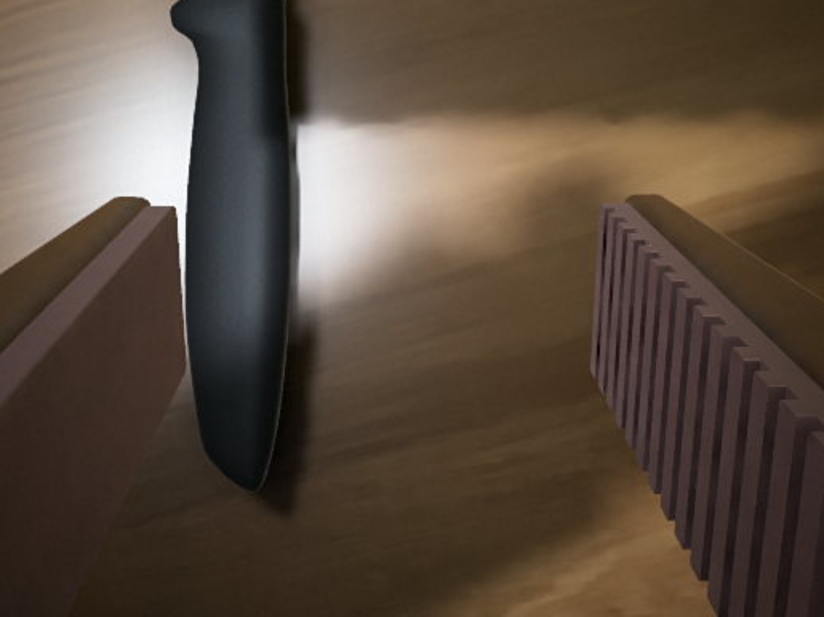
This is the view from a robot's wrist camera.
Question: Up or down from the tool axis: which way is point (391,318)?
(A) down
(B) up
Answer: (A) down

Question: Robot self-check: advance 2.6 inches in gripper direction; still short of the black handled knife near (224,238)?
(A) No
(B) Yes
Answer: (B) Yes

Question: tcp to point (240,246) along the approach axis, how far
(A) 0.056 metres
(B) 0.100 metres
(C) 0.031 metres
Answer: (B) 0.100 metres

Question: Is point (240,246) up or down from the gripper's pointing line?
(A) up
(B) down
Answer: (B) down

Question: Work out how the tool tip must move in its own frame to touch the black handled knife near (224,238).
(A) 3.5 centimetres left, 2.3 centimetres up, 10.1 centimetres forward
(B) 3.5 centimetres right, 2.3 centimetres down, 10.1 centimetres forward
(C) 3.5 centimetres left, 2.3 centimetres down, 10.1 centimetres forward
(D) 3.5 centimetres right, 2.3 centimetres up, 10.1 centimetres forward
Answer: (C) 3.5 centimetres left, 2.3 centimetres down, 10.1 centimetres forward

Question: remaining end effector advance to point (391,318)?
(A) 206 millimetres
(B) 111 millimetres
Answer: (B) 111 millimetres

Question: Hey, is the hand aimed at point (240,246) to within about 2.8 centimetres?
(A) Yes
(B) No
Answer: (B) No

